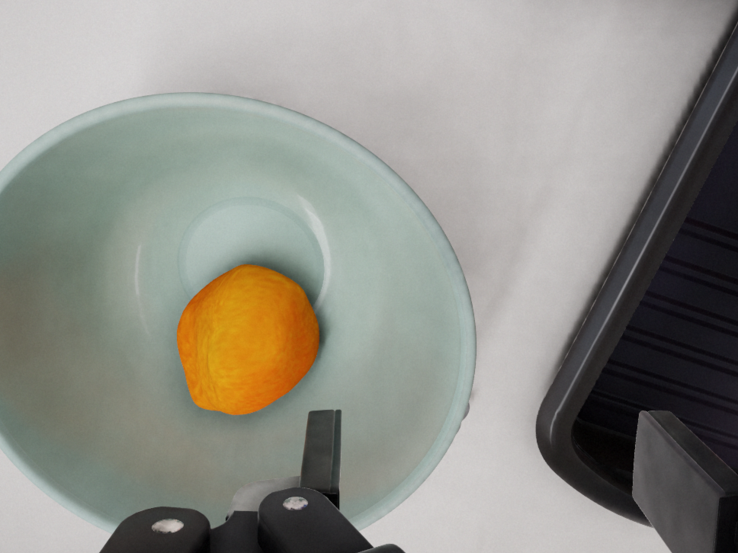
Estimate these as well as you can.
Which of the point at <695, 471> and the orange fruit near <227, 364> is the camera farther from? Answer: The orange fruit near <227, 364>.
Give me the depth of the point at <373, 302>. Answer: 30.1 centimeters.
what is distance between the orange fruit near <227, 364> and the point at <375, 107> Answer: 11.5 centimeters.
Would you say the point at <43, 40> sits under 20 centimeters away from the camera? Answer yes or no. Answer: No.
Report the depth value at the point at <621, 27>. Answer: 28.0 centimeters.
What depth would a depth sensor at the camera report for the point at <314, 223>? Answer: 29.8 centimeters.
